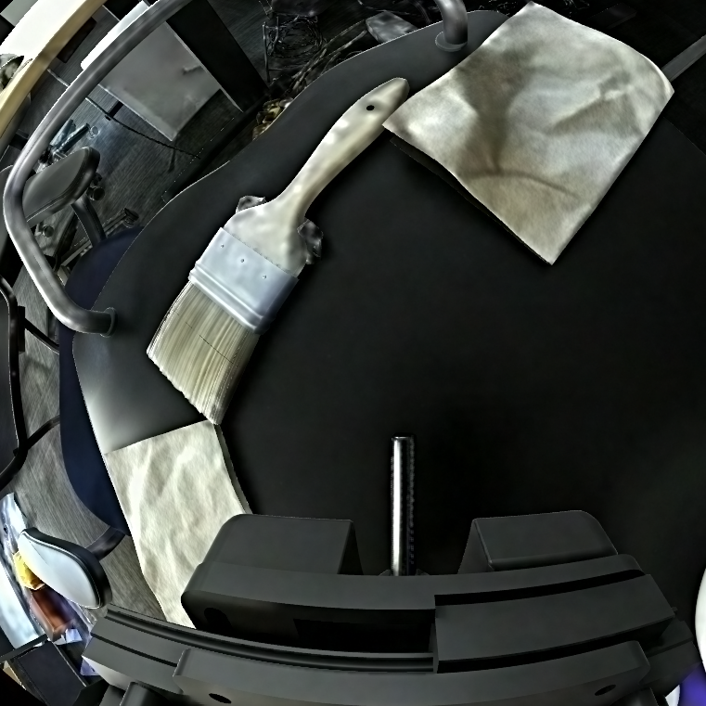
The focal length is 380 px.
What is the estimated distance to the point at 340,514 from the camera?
167 millimetres

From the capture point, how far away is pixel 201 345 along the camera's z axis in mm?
178

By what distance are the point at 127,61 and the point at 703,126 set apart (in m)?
1.81

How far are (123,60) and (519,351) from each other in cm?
138.4

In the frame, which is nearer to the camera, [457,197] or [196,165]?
[457,197]

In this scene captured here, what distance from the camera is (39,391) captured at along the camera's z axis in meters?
1.31

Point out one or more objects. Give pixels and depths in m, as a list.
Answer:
- wrinkled paper (501, 121): 0.154 m
- paint brush (237, 299): 0.176 m
- dark rod (408, 448): 0.120 m

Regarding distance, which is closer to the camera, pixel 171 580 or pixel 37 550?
pixel 171 580

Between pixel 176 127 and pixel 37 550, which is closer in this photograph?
pixel 37 550

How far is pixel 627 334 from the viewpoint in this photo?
13.7cm

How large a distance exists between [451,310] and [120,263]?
22.0 cm

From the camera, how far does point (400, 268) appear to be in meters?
0.17

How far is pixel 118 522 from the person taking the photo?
1.505ft

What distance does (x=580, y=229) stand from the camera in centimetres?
14.7

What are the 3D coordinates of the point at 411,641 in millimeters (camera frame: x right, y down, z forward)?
(6, 36, 37)

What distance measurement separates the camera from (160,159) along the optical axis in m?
1.18

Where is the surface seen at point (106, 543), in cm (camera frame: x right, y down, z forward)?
(-37.5, 26.4, 42.5)

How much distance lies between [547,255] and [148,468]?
0.777 ft
